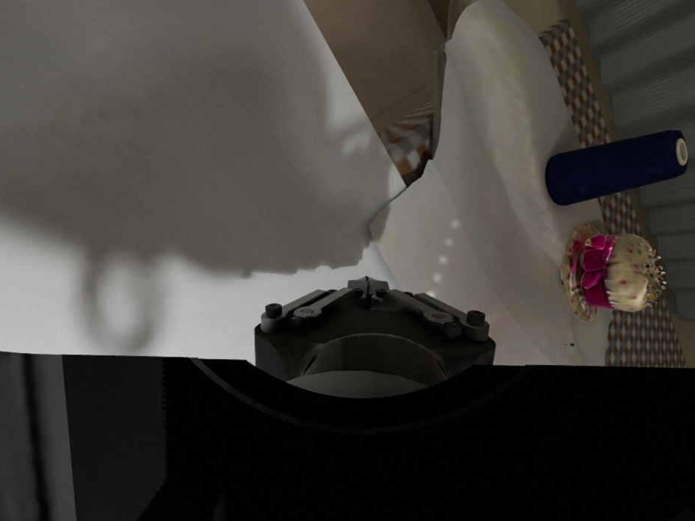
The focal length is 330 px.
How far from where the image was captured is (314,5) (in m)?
1.15

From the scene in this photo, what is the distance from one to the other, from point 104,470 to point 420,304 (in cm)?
13.3

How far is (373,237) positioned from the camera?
0.27m

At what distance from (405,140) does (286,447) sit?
0.33 metres

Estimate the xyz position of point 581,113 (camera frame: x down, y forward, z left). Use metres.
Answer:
(-0.227, 0.517, -0.360)

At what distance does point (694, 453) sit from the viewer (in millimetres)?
15

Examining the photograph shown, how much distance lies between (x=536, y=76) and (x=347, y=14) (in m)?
1.12

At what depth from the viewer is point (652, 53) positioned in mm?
1063

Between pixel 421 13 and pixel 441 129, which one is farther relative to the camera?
pixel 421 13

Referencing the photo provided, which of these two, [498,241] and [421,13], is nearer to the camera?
[498,241]

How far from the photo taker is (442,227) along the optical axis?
1.021 ft

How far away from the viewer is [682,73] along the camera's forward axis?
1.07 m

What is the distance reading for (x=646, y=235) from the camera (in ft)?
4.79

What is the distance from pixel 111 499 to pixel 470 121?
40.2cm

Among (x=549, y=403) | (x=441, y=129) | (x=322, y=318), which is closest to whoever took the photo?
(x=549, y=403)

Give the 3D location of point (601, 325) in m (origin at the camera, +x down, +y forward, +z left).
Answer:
(0.088, 0.449, -0.341)

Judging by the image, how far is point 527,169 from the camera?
0.37 meters
